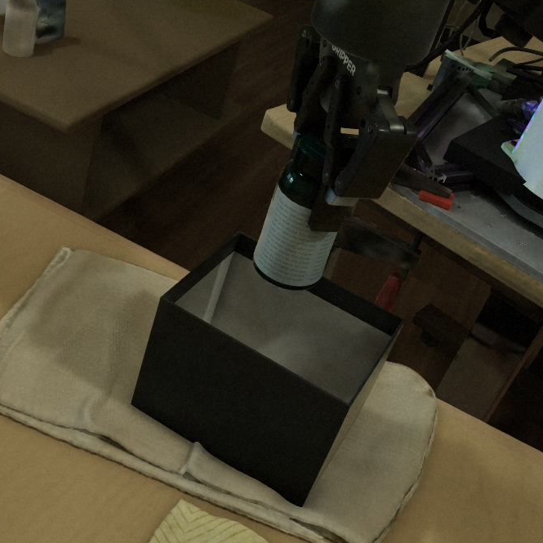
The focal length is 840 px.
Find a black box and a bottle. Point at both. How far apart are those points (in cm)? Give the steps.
Black box: pixel (240, 373), depth ≈ 57.7 cm
Bottle: pixel (277, 251), depth ≈ 57.6 cm
Offset in the image plane ≈ 8.7 cm
Depth offset = 57.7 − 57.6 = 0.1 cm
Distance = √(offset in the image plane² + depth offset²) = √(8.7² + 0.1²) = 8.7 cm
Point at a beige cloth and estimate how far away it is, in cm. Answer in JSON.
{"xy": [74, 327], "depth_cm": 69.3}
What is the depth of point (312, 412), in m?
0.562
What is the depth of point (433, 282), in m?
2.378
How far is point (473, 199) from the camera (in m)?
0.975
